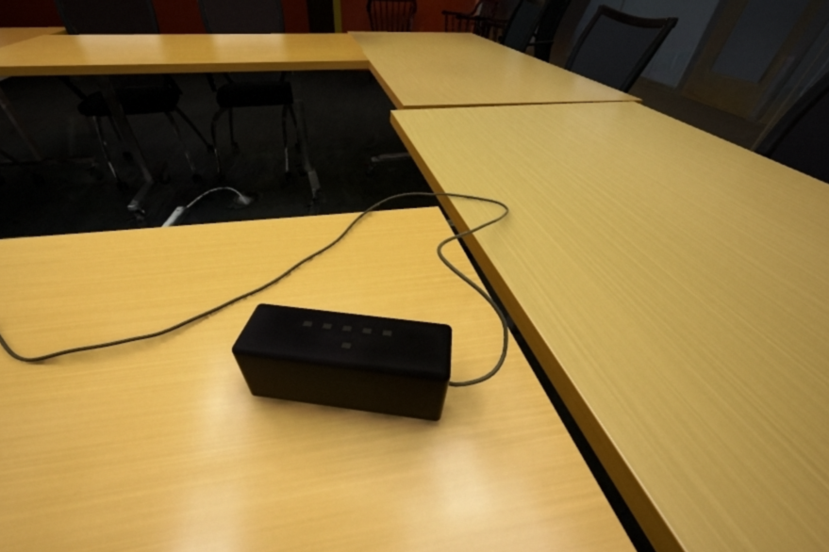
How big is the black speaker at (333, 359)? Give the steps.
Real size ≈ 18.3 cm
Opposite edges: (232, 346), (450, 374)
Size in pixels = √((450 − 232)² + (374 − 346)²) = 220 px
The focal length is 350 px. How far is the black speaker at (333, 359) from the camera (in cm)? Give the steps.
Distance from the camera = focal length × real size ÷ size in pixels = 350 × 18.3 ÷ 220 = 29.1 cm
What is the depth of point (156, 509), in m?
0.274
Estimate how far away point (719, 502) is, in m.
0.278
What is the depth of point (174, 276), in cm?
47.8
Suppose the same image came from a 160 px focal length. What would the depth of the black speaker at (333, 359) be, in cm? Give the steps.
Distance from the camera = focal length × real size ÷ size in pixels = 160 × 18.3 ÷ 220 = 13.3 cm
